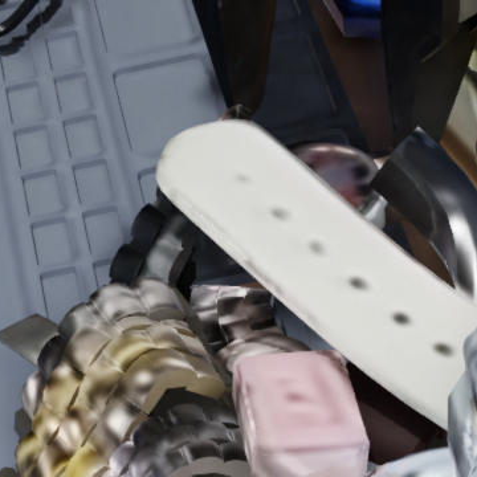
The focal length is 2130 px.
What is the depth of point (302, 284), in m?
0.31
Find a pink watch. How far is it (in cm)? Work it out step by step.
Location: (305, 408)
Opposite edges: (240, 426), (353, 389)
Span in pixels = sqrt((353 - 240)^2 + (426 - 389)^2) = 119 px
Physical span: about 1.7 cm
Depth = focal length * physical span / span in pixels = 2130 * 1.7 / 119 = 30.4 cm
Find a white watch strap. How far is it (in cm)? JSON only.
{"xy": [412, 358], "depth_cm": 31.0}
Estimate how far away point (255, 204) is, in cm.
31.7
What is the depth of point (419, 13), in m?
0.34
